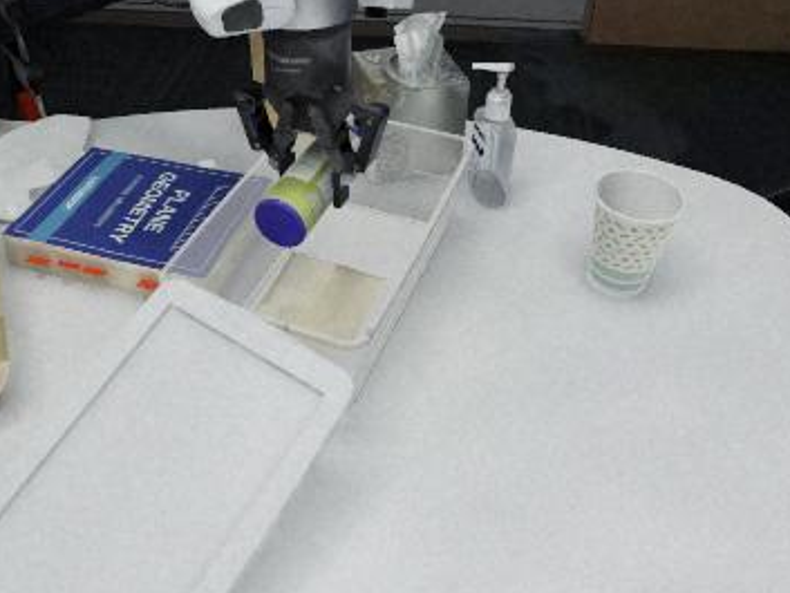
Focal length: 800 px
Which one is deeper in the image, the green spray bottle seen at (309, 193) or the small paper cup seen at (634, 206)?
Answer: the small paper cup
What's your best estimate of how long the small paper cup seen at (634, 206) is in metres?
Answer: 0.131 m
Can you estimate how wide the small paper cup seen at (634, 206) actually is in metres?
Answer: 0.076 m
What's the depth to the white bin lid seen at (227, 412) in metres?
Answer: 0.615 m
